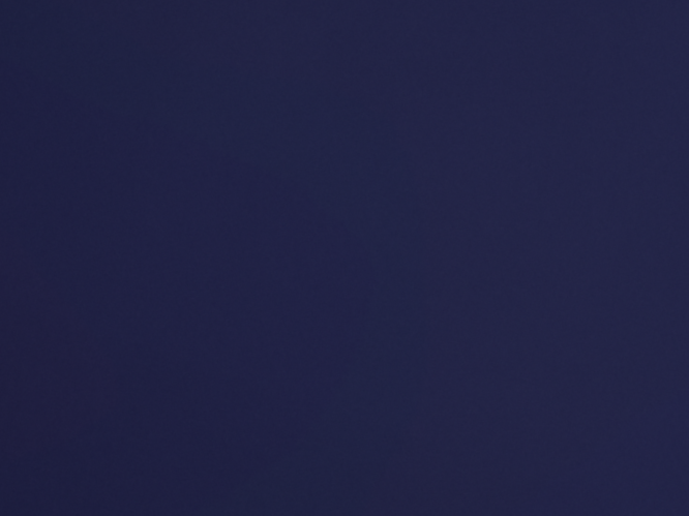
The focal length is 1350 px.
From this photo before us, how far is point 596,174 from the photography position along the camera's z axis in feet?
0.982

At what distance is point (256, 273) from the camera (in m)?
0.312

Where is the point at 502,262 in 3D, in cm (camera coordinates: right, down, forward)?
(3.6, 0.1, 30.6)

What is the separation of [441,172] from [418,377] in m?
0.049

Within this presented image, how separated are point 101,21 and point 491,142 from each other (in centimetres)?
9.2

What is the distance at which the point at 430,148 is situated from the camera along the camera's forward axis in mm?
302

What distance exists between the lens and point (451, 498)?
1.045 ft

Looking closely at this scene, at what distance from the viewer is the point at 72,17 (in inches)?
11.94

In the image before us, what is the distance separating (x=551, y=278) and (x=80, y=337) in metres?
0.111

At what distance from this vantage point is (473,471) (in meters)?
0.317

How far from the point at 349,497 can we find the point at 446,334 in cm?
4.7

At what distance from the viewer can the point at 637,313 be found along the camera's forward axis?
305mm

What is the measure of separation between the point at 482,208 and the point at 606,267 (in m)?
0.031

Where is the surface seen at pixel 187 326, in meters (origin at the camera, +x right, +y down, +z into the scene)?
(-0.037, 0.016, 0.316)

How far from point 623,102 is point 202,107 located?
0.094 meters

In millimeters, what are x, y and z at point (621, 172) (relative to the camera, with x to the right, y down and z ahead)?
(61, -19, 299)

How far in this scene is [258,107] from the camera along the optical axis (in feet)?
0.996

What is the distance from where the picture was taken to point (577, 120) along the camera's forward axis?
29.7 centimetres
